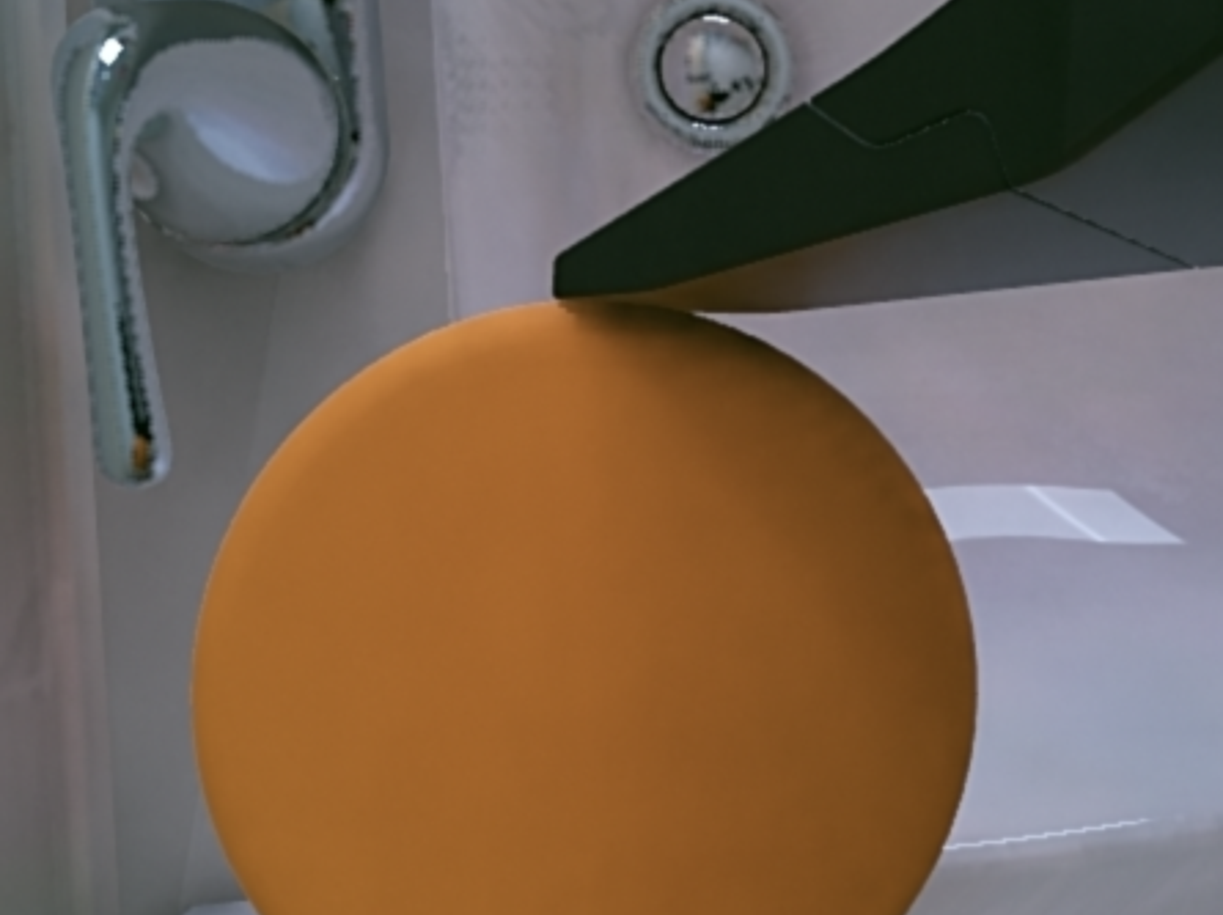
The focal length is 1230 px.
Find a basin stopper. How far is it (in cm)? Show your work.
Position in the image: (710, 48)
Opposite edges: (676, 32), (747, 104)
Size in pixels = sqrt((747 - 676)^2 + (104 - 32)^2) = 101 px
Actual size: about 3.2 cm
Depth = focal length * actual size / size in pixels = 1230 * 3.2 / 101 = 39.0 cm
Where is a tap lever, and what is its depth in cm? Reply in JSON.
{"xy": [152, 100], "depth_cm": 17.4}
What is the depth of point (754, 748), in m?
0.11
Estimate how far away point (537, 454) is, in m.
0.11
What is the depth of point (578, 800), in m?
0.11
